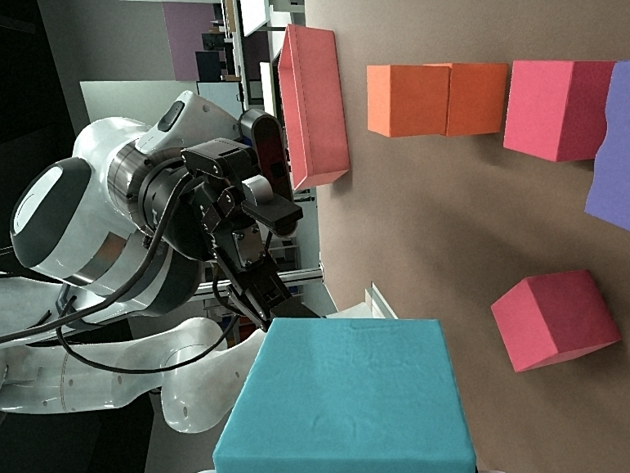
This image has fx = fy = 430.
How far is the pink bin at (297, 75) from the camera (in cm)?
93.6
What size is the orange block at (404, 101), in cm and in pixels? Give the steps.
Actual size ≈ 8.0 cm
Opposite edges: (367, 101), (447, 101)
Size in pixels = 447 − 367 = 80 px
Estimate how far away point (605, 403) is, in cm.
34.2
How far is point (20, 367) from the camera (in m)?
0.655
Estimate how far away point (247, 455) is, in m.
0.099
